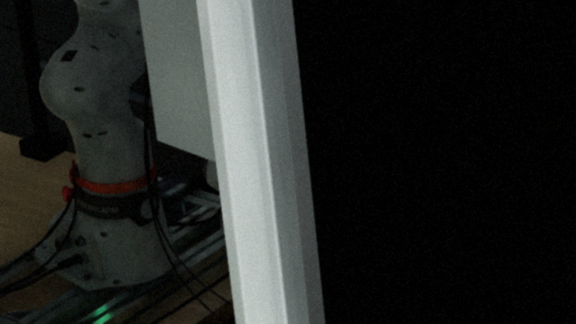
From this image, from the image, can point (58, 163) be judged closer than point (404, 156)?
No

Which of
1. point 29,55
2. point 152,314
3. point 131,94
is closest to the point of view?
point 152,314

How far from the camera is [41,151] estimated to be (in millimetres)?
3962

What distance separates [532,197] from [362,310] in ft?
0.783

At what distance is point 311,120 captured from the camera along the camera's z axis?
2.003 metres

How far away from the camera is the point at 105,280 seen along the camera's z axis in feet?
11.376

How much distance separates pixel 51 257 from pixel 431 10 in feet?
4.970

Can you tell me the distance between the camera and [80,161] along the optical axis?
3.424 meters

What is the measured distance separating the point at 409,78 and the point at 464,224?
0.182 m

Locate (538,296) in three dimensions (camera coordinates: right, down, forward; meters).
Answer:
(0.246, 0.132, 2.301)

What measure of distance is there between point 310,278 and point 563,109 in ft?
1.115

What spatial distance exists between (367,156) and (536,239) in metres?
0.282

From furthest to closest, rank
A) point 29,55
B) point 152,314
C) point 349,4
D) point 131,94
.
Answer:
1. point 131,94
2. point 29,55
3. point 152,314
4. point 349,4

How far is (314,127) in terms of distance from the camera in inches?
79.05

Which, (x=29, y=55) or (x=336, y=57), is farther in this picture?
(x=29, y=55)

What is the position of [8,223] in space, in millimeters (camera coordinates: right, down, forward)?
(-452, 100, 3784)

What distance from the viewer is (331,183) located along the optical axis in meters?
2.042

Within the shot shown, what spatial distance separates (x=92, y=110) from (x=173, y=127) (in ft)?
2.539

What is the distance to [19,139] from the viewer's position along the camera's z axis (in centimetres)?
406.7

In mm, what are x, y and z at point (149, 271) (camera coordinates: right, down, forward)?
(-205, 162, 3475)

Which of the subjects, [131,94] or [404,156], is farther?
[131,94]

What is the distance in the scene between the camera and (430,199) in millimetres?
2144

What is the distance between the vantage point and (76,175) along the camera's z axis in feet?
11.411
